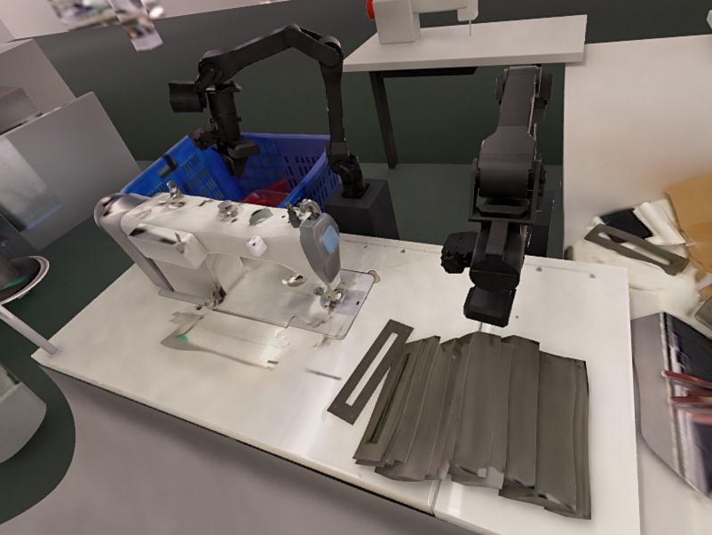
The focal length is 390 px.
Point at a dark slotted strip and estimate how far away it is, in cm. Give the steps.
Pixel: (348, 410)
Edge pixels: (339, 418), (400, 322)
Size in the image = sqrt((400 - 339)^2 + (418 - 322)^2) = 114 px
Physical size ≈ 20.3 cm
Depth = focal length * physical size / size in the image = 390 * 20.3 / 114 = 69.4 cm
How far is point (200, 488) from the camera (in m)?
0.81
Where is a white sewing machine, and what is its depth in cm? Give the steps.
Pixel: (234, 258)
Edge pixels: (99, 220), (375, 279)
Size in the image = sqrt((375 - 99)^2 + (279 - 220)^2) = 282 px
Physical size ≈ 58.7 cm
Depth = focal length * physical size / size in the image = 390 * 58.7 / 282 = 81.2 cm
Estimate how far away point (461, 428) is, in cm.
56.0
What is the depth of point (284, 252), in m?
0.71
